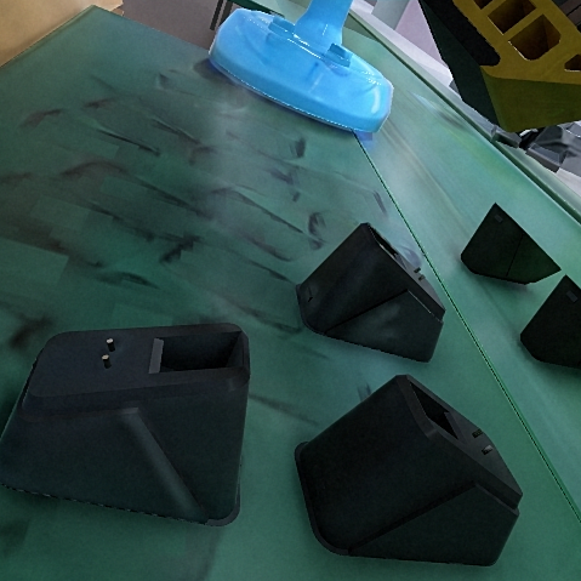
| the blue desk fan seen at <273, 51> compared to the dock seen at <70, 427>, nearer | the dock |
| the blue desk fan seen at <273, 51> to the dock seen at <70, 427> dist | 21.0 inches |
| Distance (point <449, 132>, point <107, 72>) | 25.1 inches |
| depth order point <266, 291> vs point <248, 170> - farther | point <248, 170> |
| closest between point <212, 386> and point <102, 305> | point <212, 386> |
